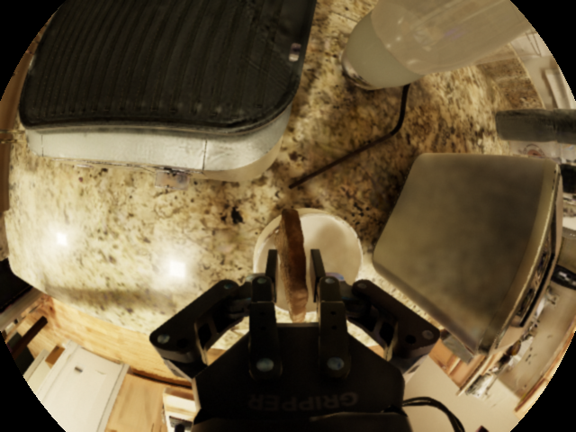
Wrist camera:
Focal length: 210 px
- est. distance pixel x=134, y=292 to the silver toaster near x=481, y=264: 375 mm
- pixel x=335, y=149/the silver toaster near x=481, y=264 closer to camera: The silver toaster near x=481, y=264
- pixel x=337, y=306 z distance from camera: 92 mm
- pixel x=337, y=284 distance from viewpoint: 113 mm
- pixel x=160, y=419 depth (from camera): 850 mm
- pixel x=160, y=419 to pixel x=335, y=149 straight line: 1973 mm
- depth of pixel x=134, y=292: 221 mm
- lens-to-pixel x=350, y=372 distance: 63 mm
